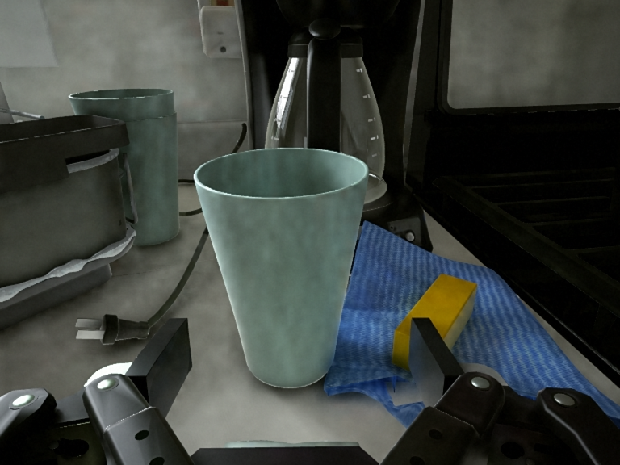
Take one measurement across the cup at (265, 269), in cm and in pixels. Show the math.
True size ≈ 13.6 cm
Opposite edges: (249, 368), (285, 147)
Size in the image = sqrt((285 - 249)^2 + (368 - 147)^2) = 224 px
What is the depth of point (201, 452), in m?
0.084
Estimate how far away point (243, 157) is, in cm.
22.8
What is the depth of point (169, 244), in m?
0.397
